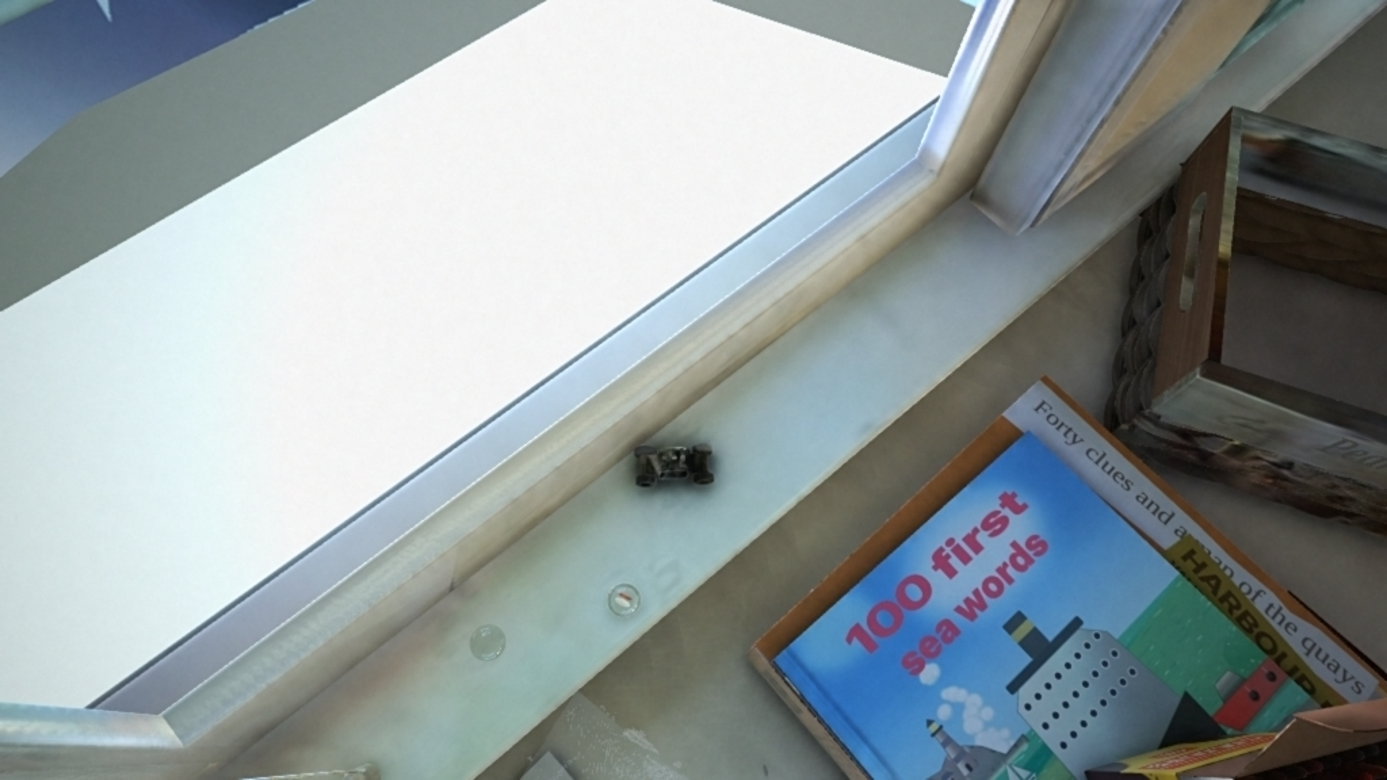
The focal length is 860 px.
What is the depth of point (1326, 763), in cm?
33.7
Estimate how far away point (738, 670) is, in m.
0.514
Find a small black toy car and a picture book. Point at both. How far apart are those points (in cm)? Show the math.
Small black toy car: pixel (671, 458), depth ≈ 46.9 cm
Picture book: pixel (942, 675), depth ≈ 45.5 cm
Offset in the image plane ≈ 18.2 cm
Depth offset = 46.9 - 45.5 = 1.4 cm
Distance = sqrt(offset in the image plane^2 + depth offset^2) = sqrt(18.2^2 + 1.4^2) = 18.3 cm
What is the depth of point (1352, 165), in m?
0.528
